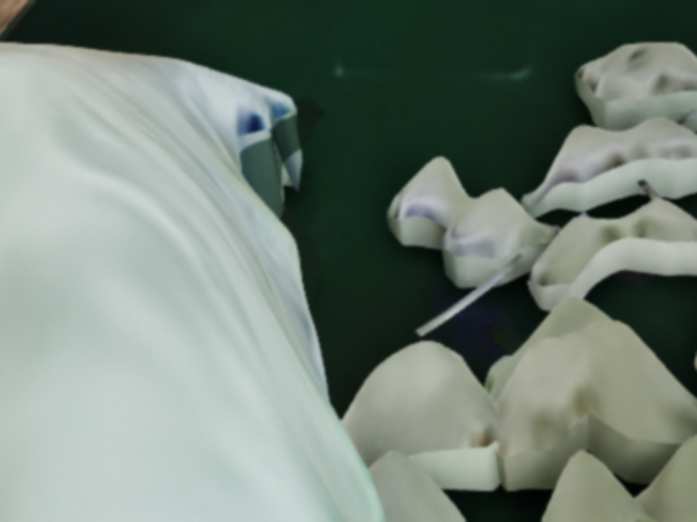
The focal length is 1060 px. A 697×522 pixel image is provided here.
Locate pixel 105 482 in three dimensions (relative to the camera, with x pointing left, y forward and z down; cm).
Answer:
(2.7, 12.0, 2.5)

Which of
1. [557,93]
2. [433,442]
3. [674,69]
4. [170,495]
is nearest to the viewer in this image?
[170,495]

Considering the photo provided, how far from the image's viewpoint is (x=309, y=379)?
147 mm

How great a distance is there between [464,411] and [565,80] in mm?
116

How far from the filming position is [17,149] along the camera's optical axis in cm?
15.4

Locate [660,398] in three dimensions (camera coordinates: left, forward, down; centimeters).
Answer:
(-5.0, 16.8, 2.2)

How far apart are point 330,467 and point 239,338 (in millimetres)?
21

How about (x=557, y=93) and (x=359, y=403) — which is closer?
(x=359, y=403)

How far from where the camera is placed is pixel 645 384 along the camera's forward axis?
6.69 inches

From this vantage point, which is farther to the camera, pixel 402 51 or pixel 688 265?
pixel 402 51

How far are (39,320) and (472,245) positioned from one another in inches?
3.77

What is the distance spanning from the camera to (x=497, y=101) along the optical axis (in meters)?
0.257

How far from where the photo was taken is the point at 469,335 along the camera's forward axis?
204 mm

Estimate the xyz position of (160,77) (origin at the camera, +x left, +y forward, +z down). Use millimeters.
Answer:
(38, 213, -37)

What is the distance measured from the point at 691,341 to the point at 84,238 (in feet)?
0.374

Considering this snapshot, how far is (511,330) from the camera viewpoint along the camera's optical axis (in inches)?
8.00

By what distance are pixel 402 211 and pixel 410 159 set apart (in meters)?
0.031

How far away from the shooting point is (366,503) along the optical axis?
0.458ft

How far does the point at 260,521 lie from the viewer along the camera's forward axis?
116 millimetres

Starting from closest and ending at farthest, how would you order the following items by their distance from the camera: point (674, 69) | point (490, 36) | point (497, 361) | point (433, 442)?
point (433, 442)
point (497, 361)
point (674, 69)
point (490, 36)

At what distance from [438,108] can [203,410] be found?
0.150 meters

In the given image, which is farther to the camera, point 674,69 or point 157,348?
point 674,69

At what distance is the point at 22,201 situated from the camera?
14.8cm
